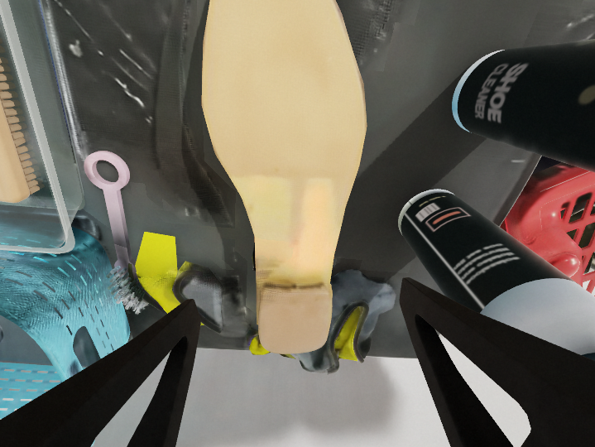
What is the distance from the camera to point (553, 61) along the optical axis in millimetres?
123

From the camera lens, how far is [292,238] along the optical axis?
0.182 metres

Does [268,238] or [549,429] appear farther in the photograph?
[268,238]

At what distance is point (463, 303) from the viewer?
144mm

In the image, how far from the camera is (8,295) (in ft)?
0.528

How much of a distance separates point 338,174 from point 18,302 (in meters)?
0.211

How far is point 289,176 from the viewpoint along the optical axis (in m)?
0.162

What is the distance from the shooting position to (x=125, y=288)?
9.67 inches

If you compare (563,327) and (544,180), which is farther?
(544,180)

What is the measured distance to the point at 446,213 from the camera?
0.606ft

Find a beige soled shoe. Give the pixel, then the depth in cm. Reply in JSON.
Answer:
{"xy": [281, 152], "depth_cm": 15.6}

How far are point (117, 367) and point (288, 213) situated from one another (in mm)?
120

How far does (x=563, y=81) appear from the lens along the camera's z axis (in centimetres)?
11.4

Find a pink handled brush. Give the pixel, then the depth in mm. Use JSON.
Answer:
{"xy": [118, 162], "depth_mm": 196}

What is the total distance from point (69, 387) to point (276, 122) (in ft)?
0.442

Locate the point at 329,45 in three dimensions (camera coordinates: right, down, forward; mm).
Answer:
(16, -88, 136)

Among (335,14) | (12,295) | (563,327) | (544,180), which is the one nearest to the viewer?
(563,327)

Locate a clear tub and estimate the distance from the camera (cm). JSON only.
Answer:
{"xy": [30, 32], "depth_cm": 14.3}

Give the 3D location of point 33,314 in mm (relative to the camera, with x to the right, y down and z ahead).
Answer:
(-166, 57, 166)

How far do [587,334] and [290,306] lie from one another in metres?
0.148
